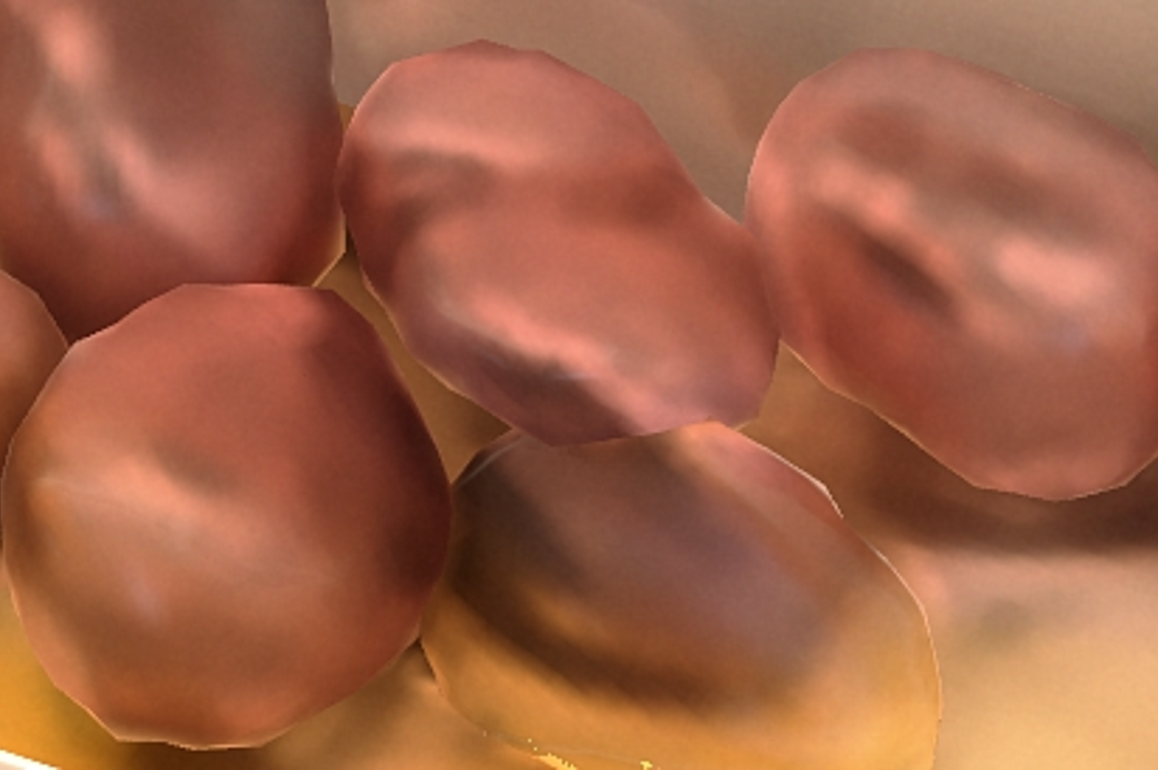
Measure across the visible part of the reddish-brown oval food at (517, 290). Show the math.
Real span ≈ 3.5 cm
Edges: (427, 370), (674, 154)
Span in the image = sqrt((674 - 427)^2 + (370 - 154)^2) = 328 px
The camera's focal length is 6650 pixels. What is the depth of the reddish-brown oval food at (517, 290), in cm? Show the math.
Depth = focal length * real span / span in the image = 6650 * 3.5 / 328 = 71.0 cm
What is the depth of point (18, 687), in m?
0.678
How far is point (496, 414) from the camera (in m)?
0.671
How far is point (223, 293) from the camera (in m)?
0.677
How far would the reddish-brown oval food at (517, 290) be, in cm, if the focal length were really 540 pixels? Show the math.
Depth = focal length * real span / span in the image = 540 * 3.5 / 328 = 5.8 cm
